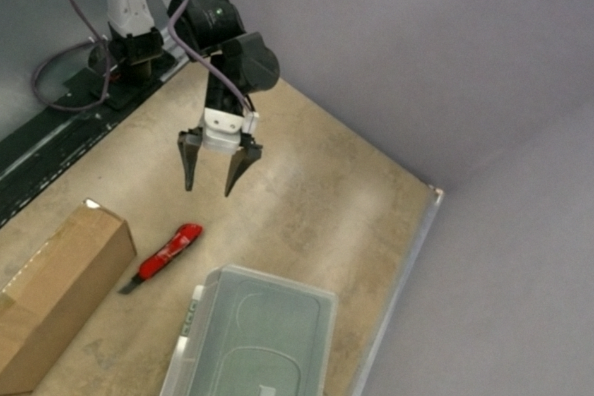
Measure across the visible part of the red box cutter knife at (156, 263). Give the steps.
Actual span ~ 18.1 cm
Edge pixels: (125, 294), (197, 224)
Span in pixels = sqrt((197 - 125)**2 + (294 - 224)**2) = 100 px
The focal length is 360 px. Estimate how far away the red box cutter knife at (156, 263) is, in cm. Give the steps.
Depth = focal length * actual span / span in pixels = 360 * 18.1 / 100 = 65.2 cm
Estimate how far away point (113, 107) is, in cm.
75.6
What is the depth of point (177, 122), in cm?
81.3
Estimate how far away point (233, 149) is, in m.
0.462
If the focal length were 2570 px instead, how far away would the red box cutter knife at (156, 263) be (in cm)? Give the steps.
Depth = focal length * actual span / span in pixels = 2570 * 18.1 / 100 = 465.2 cm
